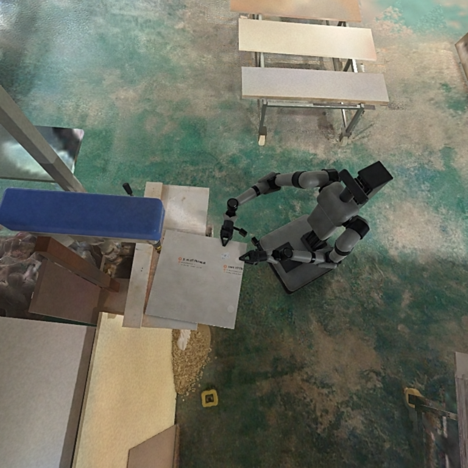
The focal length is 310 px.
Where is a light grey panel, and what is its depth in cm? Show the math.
Pixel: (198, 279)
Opposite edges: (189, 321), (204, 235)
Size in pixels = sqrt((204 - 189)^2 + (321 - 235)^2) = 87 px
Physical size: about 44.6 cm
Depth = focal length * physical size / size in pixels = 310 * 44.6 / 87 = 158.9 cm
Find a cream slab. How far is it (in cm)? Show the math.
Pixel: (250, 45)
Opposite edges: (238, 32), (373, 43)
Size in pixels = sqrt((373 - 238)^2 + (43 - 32)^2) = 135 px
Physical size: about 119.6 cm
Depth = focal length * physical size / size in pixels = 310 * 119.6 / 135 = 274.6 cm
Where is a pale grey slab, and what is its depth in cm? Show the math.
Pixel: (290, 83)
Opposite edges: (241, 82), (386, 88)
Size in pixels = sqrt((386 - 241)^2 + (88 - 82)^2) = 145 px
Physical size: about 119.8 cm
Depth = focal length * physical size / size in pixels = 310 * 119.8 / 145 = 256.1 cm
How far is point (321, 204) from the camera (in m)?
1.597
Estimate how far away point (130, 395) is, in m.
1.668
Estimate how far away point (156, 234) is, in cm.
119.9
